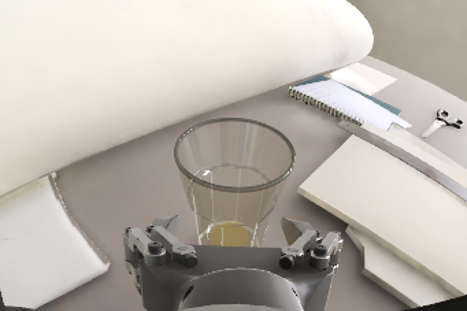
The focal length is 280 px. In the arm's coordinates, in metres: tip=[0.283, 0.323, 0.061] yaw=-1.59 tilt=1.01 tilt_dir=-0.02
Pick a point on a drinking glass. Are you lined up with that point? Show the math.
Drinking glass: pixel (240, 160)
Going straight down, the gripper lands at: (228, 245)
Gap right in the image ≈ 0.008 m
Gap up in the image ≈ 0.042 m
Image right, in the arm's axes = (cos(yaw), sin(yaw)) = (cos(-1.59), sin(-1.59)) = (-0.019, -1.000)
Image up, in the arm's axes = (-sin(yaw), cos(yaw)) = (1.000, -0.019)
Move = gap right * image right + gap up * image up = 0.008 * (-0.019, -1.000) + 0.042 * (1.000, -0.019) = (0.042, -0.009) m
New position = tip + move = (0.283, 0.323) + (0.042, -0.009) = (0.325, 0.314) m
Distance to move = sqrt(0.042^2 + (-0.009)^2) = 0.043 m
Lined up (within 0.02 m)? 0.043 >= 0.02, so no
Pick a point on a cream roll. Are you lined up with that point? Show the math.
Cream roll: pixel (140, 65)
Going straight down, the gripper lands at: (228, 245)
Gap right in the image ≈ -0.100 m
Gap up in the image ≈ 0.140 m
Image right, in the arm's axes = (cos(yaw), sin(yaw)) = (cos(-1.59), sin(-1.59)) = (-0.019, -1.000)
Image up, in the arm's axes = (-sin(yaw), cos(yaw)) = (1.000, -0.019)
Move = gap right * image right + gap up * image up = -0.100 * (-0.019, -1.000) + 0.140 * (1.000, -0.019) = (0.142, 0.097) m
New position = tip + move = (0.283, 0.323) + (0.142, 0.097) = (0.425, 0.420) m
Distance to move = sqrt(0.142^2 + 0.097^2) = 0.172 m
Lined up (within 0.02 m)? 0.172 >= 0.02, so no
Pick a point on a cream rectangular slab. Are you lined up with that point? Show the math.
Cream rectangular slab: pixel (341, 181)
Going straight down, the gripper lands at: (228, 245)
Gap right in the image ≈ 0.139 m
Gap up in the image ≈ 0.088 m
Image right, in the arm's axes = (cos(yaw), sin(yaw)) = (cos(-1.59), sin(-1.59)) = (-0.019, -1.000)
Image up, in the arm's axes = (-sin(yaw), cos(yaw)) = (1.000, -0.019)
Move = gap right * image right + gap up * image up = 0.139 * (-0.019, -1.000) + 0.088 * (1.000, -0.019) = (0.085, -0.141) m
New position = tip + move = (0.283, 0.323) + (0.085, -0.141) = (0.368, 0.182) m
Distance to move = sqrt(0.085^2 + (-0.141)^2) = 0.165 m
Lined up (within 0.02 m)? 0.165 >= 0.02, so no
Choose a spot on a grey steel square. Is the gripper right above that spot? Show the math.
Grey steel square: pixel (464, 195)
Going straight down, the gripper lands at: (228, 245)
Gap right in the image ≈ 0.348 m
Gap up in the image ≈ 0.065 m
Image right, in the arm's axes = (cos(yaw), sin(yaw)) = (cos(-1.59), sin(-1.59)) = (-0.019, -1.000)
Image up, in the arm's axes = (-sin(yaw), cos(yaw)) = (1.000, -0.019)
Move = gap right * image right + gap up * image up = 0.348 * (-0.019, -1.000) + 0.065 * (1.000, -0.019) = (0.058, -0.349) m
New position = tip + move = (0.283, 0.323) + (0.058, -0.349) = (0.341, -0.026) m
Distance to move = sqrt(0.058^2 + (-0.349)^2) = 0.354 m
Lined up (within 0.02 m)? 0.354 >= 0.02, so no
